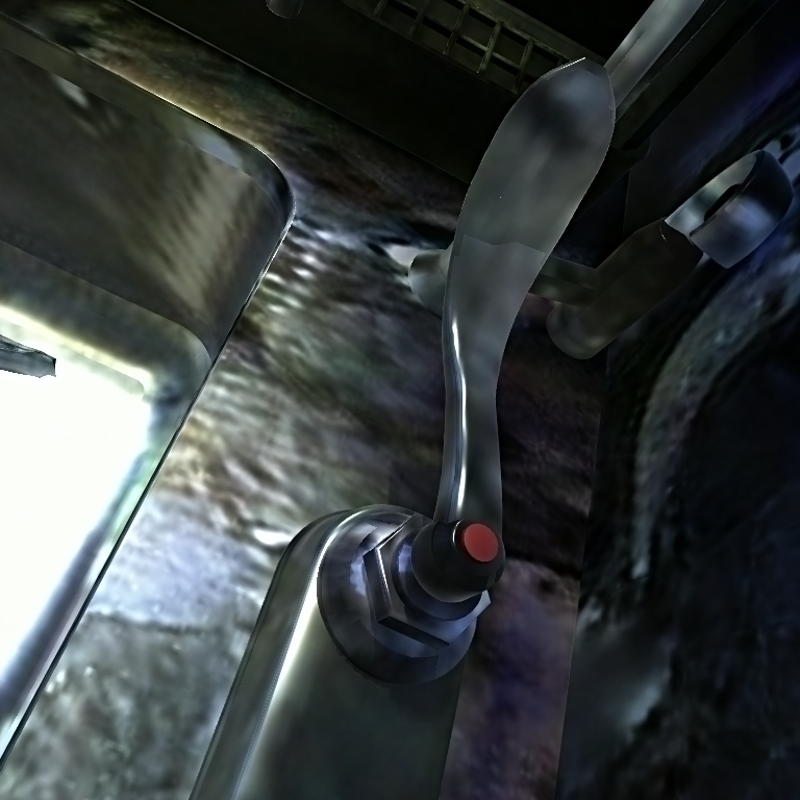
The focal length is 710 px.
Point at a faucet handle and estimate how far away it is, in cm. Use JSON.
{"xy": [545, 134], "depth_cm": 16.3}
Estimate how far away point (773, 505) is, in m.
0.166
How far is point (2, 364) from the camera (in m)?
0.354
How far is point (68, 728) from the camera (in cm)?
16.3
